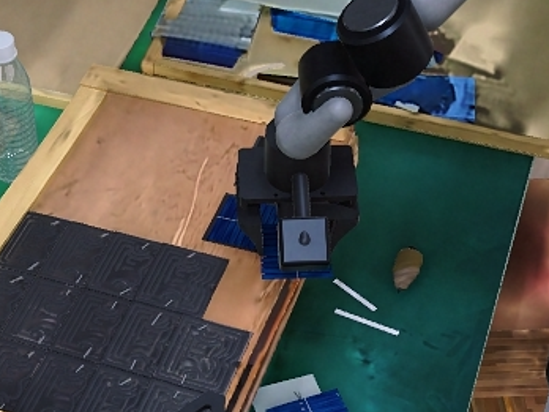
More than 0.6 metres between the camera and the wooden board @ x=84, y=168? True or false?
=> true
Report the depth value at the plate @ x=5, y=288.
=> ~1.27 metres
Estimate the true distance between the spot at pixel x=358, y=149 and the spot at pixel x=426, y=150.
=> ~0.08 metres
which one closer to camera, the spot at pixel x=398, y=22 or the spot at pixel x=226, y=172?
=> the spot at pixel x=398, y=22
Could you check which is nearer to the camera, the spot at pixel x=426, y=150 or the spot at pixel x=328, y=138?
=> the spot at pixel x=328, y=138
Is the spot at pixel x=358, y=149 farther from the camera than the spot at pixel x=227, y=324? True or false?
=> true
